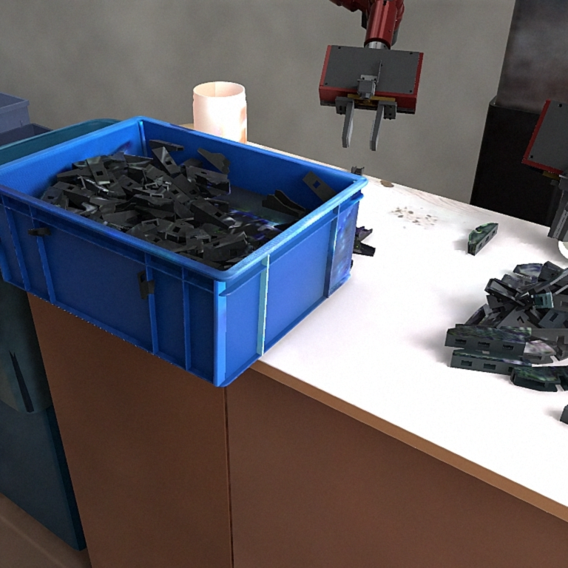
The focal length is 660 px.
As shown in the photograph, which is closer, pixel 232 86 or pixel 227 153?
pixel 227 153

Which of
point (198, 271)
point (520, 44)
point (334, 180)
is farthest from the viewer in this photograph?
point (520, 44)

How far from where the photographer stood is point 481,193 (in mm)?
1305

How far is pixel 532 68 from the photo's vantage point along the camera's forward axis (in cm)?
116.1

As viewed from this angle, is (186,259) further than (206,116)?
No

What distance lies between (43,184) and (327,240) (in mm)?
334

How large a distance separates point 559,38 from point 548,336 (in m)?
0.683

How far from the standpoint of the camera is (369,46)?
104.0 centimetres

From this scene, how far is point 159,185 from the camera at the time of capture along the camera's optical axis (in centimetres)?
74.6

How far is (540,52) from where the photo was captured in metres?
1.143

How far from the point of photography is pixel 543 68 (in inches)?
45.38

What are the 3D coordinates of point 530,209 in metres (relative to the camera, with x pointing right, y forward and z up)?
(0.472, 1.273, 0.142)

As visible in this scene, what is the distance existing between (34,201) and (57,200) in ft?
0.224

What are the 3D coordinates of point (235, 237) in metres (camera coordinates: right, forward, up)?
(-0.045, 0.623, 0.044)

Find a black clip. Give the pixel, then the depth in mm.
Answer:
(163, 156), 789 mm

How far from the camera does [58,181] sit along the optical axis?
755 millimetres

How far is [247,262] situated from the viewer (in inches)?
22.10

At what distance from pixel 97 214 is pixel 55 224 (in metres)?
0.077
